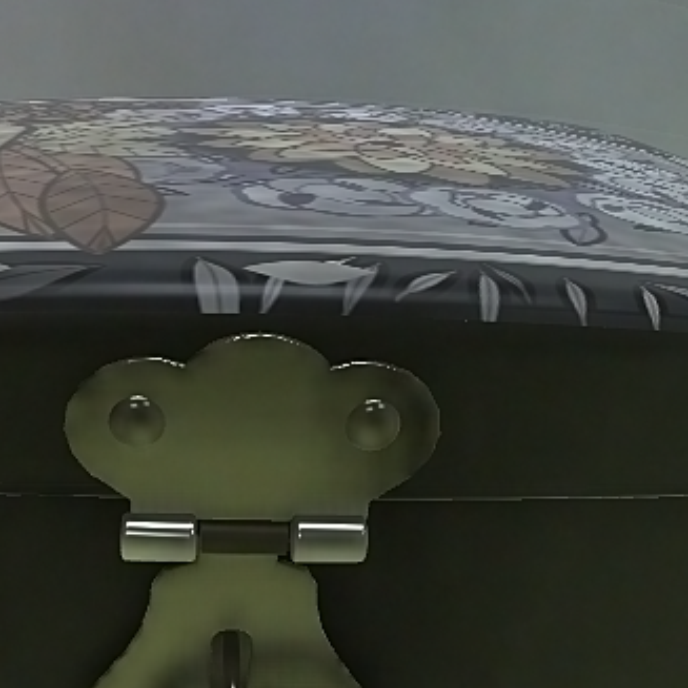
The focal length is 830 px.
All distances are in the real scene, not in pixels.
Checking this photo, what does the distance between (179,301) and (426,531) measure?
23 millimetres

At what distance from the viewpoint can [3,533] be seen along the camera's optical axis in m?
0.051

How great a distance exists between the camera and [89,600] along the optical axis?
5.4cm

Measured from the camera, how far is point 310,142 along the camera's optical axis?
0.340ft

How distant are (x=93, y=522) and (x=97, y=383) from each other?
0.012 metres

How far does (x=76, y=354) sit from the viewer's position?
4.6 centimetres

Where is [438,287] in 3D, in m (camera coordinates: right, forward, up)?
(0.006, 0.050, 0.003)

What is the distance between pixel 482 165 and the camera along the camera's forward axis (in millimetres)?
98

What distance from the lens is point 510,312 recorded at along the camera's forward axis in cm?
5.0

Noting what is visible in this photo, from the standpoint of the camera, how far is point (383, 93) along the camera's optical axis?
0.264 m

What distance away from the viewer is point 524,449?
5.3 centimetres

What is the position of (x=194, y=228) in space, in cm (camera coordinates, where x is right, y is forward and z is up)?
(-1.0, 5.8, 0.8)

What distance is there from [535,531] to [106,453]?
3.1 cm

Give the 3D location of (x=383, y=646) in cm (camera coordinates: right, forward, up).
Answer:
(0.4, 6.0, -2.3)

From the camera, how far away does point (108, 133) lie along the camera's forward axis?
4.09 inches
